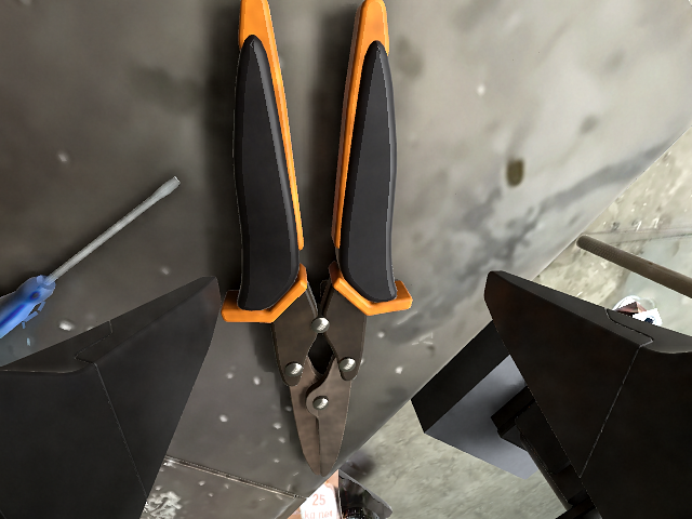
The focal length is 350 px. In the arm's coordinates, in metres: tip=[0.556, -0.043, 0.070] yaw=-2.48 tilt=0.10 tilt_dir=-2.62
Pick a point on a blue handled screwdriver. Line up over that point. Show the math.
Blue handled screwdriver: pixel (11, 311)
Spot straight below the gripper: (328, 212)
Error right in the picture ≈ -0.156 m
Error up in the picture ≈ -0.039 m
Picture right, in the arm's axes = (cos(yaw), sin(yaw)) = (cos(-2.48), sin(-2.48)) = (-0.789, -0.614)
Picture up, in the arm's axes = (-sin(yaw), cos(yaw)) = (0.614, -0.789)
Move = error right * picture right + error up * picture up = -0.156 * (-0.789, -0.614) + (-0.039) * (0.614, -0.789) = (0.099, 0.127) m
Target = tip + move = (0.556, -0.043) + (0.099, 0.127) = (0.655, 0.084) m
Length of the move = sqrt(0.099^2 + 0.127^2) = 0.161 m
Already lined up (within 0.02 m)? 0.161 >= 0.02, so no
